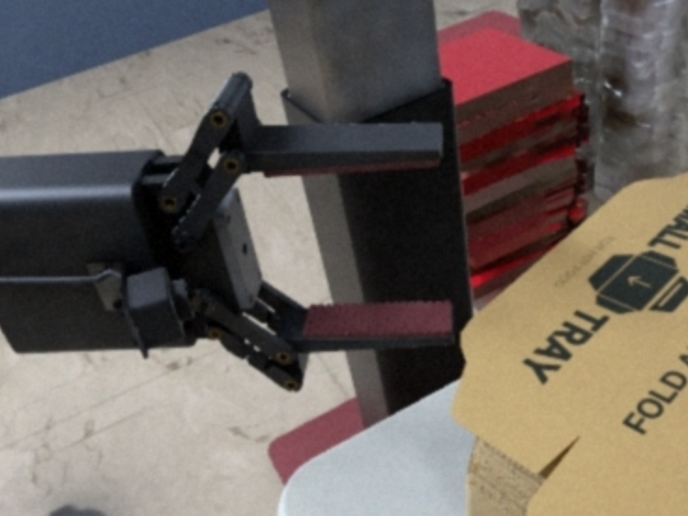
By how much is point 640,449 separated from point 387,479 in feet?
0.694

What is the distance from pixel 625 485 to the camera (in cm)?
21.8

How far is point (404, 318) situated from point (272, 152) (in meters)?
0.106

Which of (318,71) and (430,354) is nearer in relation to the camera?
(318,71)

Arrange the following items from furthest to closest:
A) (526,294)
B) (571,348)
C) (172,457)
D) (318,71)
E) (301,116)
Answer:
(172,457) > (301,116) > (318,71) > (526,294) > (571,348)

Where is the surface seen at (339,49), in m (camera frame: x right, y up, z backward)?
(-0.005, 0.207, -0.687)

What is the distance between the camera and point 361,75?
28.07 inches

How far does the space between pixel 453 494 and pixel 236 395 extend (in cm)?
117.2

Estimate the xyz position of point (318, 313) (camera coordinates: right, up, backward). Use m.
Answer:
(-0.012, -0.027, -0.336)

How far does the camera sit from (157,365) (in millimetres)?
1641

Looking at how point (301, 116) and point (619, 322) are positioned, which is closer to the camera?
point (619, 322)

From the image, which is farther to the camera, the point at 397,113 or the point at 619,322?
the point at 397,113

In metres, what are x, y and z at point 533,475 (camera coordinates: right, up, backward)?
(0.064, -0.073, -0.233)

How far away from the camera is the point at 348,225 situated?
804 millimetres

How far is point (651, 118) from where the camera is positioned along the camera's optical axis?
1.565m

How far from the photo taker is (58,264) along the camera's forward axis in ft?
1.000

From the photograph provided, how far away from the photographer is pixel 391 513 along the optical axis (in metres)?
0.396

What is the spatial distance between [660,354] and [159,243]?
20.6 cm

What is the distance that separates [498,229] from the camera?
1.434 metres

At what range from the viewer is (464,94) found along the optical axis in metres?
1.260

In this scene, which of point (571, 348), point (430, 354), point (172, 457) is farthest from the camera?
point (172, 457)

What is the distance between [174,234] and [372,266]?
55.5 centimetres

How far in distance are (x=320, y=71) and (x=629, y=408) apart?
53.7 centimetres
